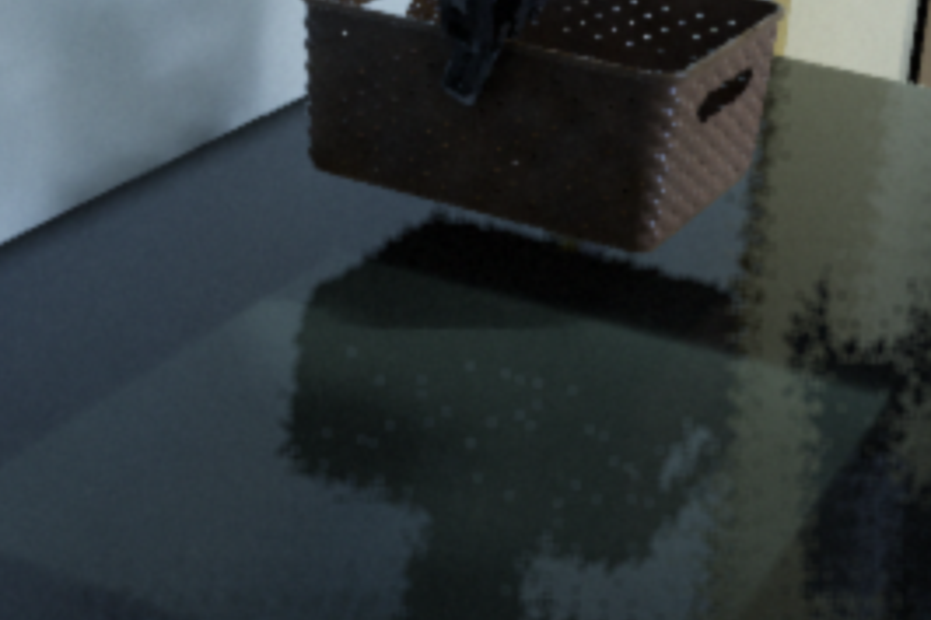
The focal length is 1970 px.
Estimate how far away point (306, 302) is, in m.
1.047
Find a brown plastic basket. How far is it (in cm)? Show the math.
Pixel: (607, 176)
Edge pixels: (304, 43), (755, 137)
Span in pixels = sqrt((755 - 304)^2 + (137 - 43)^2) = 461 px
Physical span ≈ 26.5 cm
Distance = focal length * physical span / span in pixels = 1970 * 26.5 / 461 = 113.2 cm
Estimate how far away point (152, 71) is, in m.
1.181
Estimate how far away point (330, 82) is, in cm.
109.4
